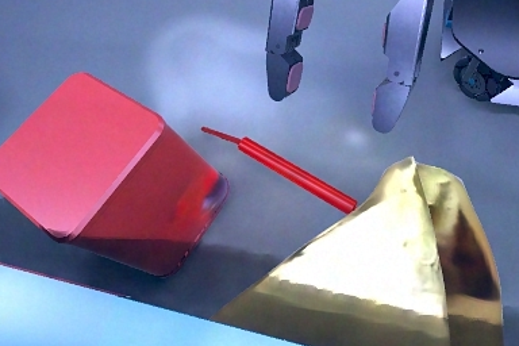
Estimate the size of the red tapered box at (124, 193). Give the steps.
True size ≈ 53.5 cm
Edge pixels: (33, 113), (190, 252)
Size in the image = √((190 - 33)² + (252 - 113)²) = 210 px
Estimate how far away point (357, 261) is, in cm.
59.4
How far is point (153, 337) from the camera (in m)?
0.287
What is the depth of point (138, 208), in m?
0.773
